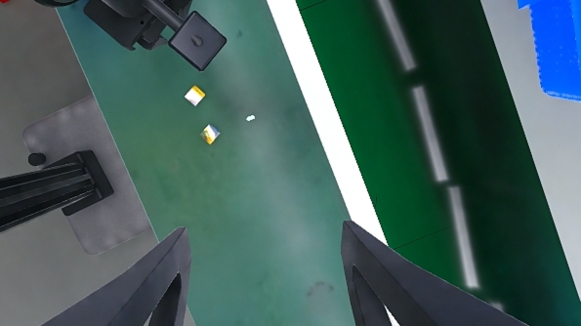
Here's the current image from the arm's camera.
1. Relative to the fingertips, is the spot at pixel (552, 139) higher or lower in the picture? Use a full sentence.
In the picture, the spot at pixel (552, 139) appears higher than the fingertips.
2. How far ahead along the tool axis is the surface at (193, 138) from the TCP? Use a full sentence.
Projected onto the approach axis, the distance from the fingertips to the surface at (193, 138) comes to 15.3 inches.
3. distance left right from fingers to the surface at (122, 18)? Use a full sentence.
Measured left/right from the fingertips, the surface at (122, 18) sits 5.4 inches left.
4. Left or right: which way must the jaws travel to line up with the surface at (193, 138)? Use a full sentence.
Horizontally, the surface at (193, 138) is offset from the gripper to the left.
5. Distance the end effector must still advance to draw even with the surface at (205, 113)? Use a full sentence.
To be level with the surface at (205, 113), the gripper must still advance 15.9 inches.
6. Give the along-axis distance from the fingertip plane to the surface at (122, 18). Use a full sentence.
Along the gripper's pointing direction, the surface at (122, 18) lies ahead of the fingertips by 11.0 inches.
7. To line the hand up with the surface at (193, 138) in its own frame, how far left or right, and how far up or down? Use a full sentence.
The sideways and vertical offset from the gripper's axis to the surface at (193, 138) is 4.1 inches left and 5.8 inches down.
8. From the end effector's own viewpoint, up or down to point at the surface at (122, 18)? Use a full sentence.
For the fingers to point right at the surface at (122, 18), the wrist-cam view says move up.
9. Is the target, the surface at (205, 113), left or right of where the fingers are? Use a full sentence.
To line up with the surface at (205, 113), the gripper must shift left.
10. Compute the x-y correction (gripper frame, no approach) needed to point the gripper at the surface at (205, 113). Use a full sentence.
To center the surface at (205, 113) on the tool axis, the gripper moves 3.3 inches left and 4.4 inches down.
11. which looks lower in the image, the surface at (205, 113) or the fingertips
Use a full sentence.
The fingertips are lower in the image.
